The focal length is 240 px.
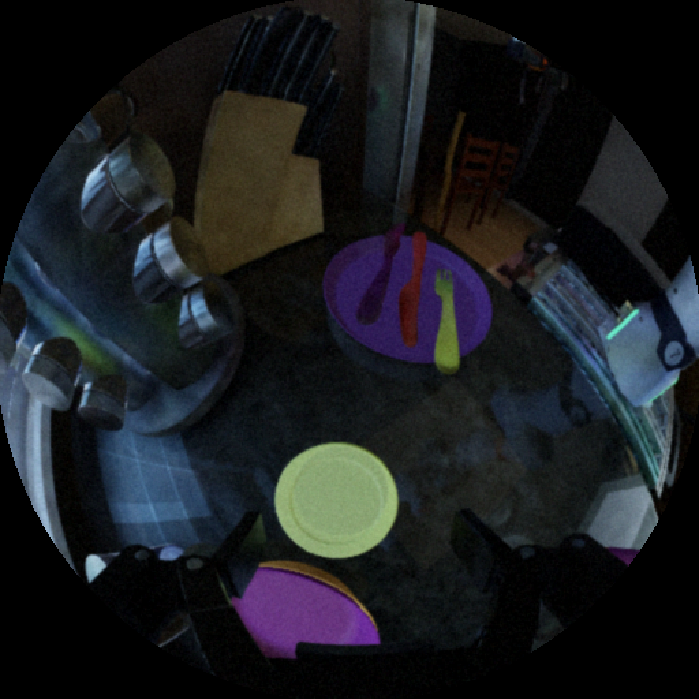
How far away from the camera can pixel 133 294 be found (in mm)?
95

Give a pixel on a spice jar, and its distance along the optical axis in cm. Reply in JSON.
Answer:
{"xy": [122, 197], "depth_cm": 5.7}

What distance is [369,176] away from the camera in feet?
1.445

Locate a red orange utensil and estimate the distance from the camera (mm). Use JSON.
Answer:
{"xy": [419, 249], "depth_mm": 275}

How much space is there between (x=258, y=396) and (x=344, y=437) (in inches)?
3.27

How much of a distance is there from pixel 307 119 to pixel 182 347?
258mm

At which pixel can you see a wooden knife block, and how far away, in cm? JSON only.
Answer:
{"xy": [245, 144], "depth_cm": 16.3}

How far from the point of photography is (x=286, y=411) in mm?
196

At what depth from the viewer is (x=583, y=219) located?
0.902 ft

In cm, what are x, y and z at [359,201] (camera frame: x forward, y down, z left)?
(38.3, -26.7, -1.8)

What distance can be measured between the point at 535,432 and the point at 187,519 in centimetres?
33.3

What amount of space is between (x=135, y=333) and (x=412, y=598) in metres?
0.274

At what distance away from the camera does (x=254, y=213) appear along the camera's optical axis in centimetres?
23.5

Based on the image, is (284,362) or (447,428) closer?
(447,428)

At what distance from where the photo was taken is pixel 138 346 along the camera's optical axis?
0.382 feet

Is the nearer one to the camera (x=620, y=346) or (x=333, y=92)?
(x=333, y=92)

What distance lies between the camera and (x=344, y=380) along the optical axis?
0.695 feet

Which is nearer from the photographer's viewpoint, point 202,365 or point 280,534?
point 280,534

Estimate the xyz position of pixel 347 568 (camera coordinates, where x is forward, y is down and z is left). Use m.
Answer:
(0.131, 0.165, 0.002)

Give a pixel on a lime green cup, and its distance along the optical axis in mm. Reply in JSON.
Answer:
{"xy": [346, 486], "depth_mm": 96}

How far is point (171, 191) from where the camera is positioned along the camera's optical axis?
81 millimetres
